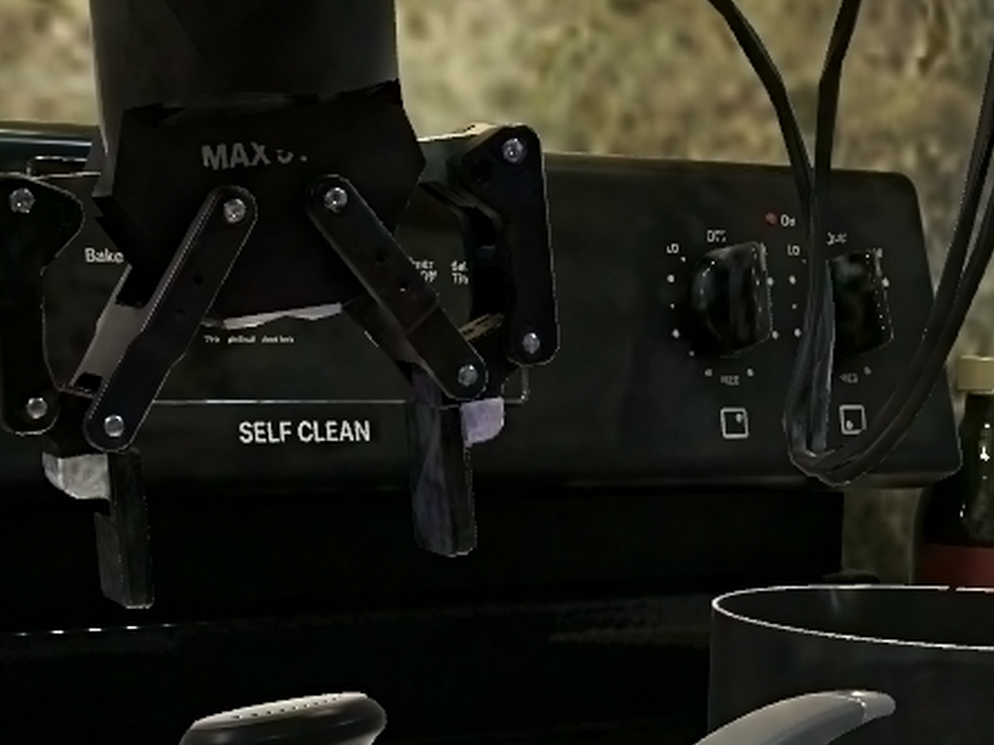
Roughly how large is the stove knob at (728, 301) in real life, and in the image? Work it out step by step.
Real span ≈ 5.0 cm
Edge pixels: (722, 248), (735, 357)
Span in the image = √((735 − 722)² + (357 − 248)²) = 110 px
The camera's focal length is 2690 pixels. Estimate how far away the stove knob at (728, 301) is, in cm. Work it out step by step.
Distance = focal length × real span ÷ span in the image = 2690 × 5.0 ÷ 110 = 122.3 cm
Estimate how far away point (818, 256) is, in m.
0.642
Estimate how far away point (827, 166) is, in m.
0.642
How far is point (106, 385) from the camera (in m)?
0.621
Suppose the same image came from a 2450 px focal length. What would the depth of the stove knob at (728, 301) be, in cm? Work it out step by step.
Distance = focal length × real span ÷ span in the image = 2450 × 5.0 ÷ 110 = 111.4 cm
